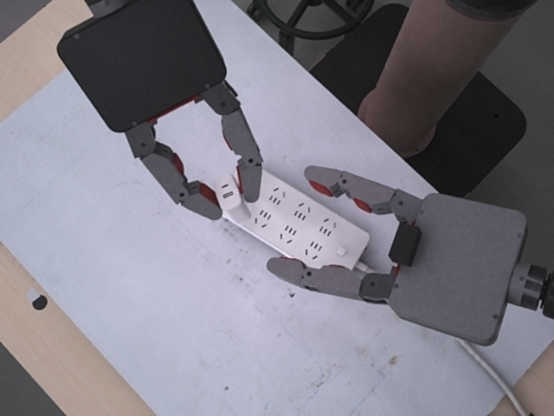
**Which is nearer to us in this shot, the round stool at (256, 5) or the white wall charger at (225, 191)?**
The white wall charger, it seems.

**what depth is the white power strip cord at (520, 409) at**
Depth: 76.6 cm.

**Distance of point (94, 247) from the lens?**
81.3 cm, roughly.

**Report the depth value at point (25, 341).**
Approximately 80.0 cm.

